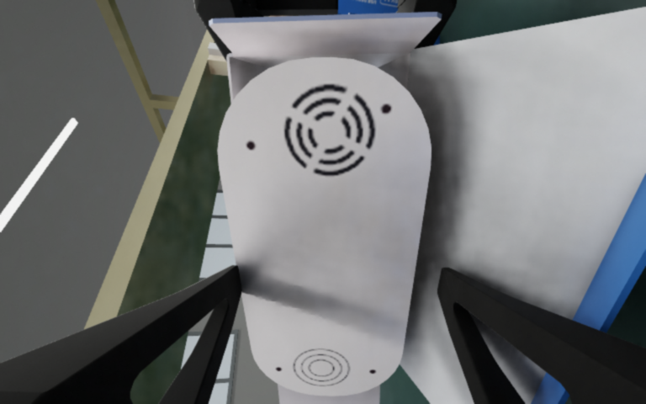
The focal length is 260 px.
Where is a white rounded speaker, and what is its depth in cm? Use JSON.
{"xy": [320, 306], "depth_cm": 12.2}
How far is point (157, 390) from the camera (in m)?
0.45
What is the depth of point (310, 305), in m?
0.12
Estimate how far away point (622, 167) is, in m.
0.06
